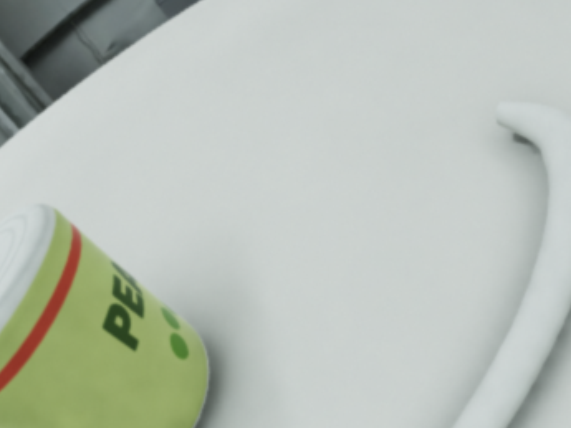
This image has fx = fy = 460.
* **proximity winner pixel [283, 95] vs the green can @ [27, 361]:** the green can @ [27, 361]
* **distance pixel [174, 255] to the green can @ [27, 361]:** 8.0 centimeters
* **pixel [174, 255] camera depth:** 13.9 centimeters
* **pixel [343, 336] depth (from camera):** 8.9 centimeters
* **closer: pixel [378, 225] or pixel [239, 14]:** pixel [378, 225]
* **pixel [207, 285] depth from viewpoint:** 12.1 centimeters
